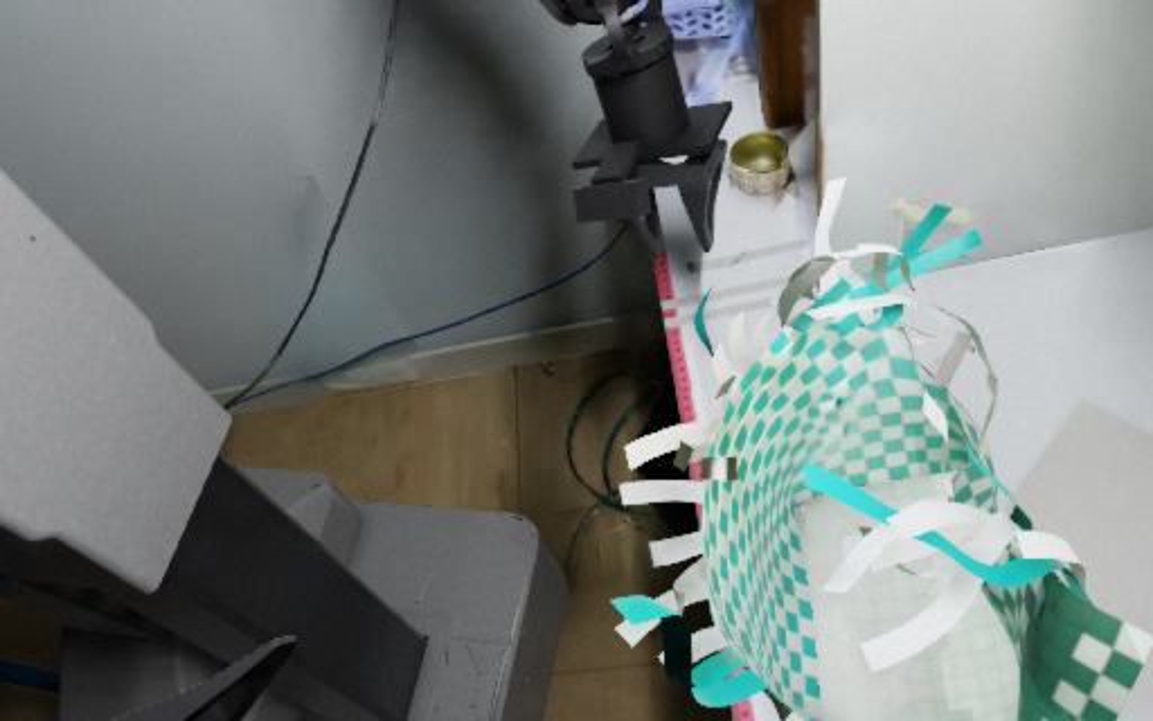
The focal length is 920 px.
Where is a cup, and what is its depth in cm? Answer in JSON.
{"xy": [760, 147], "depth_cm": 86.9}
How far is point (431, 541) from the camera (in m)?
1.317
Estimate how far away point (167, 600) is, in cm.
81.1
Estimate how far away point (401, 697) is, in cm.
116.5
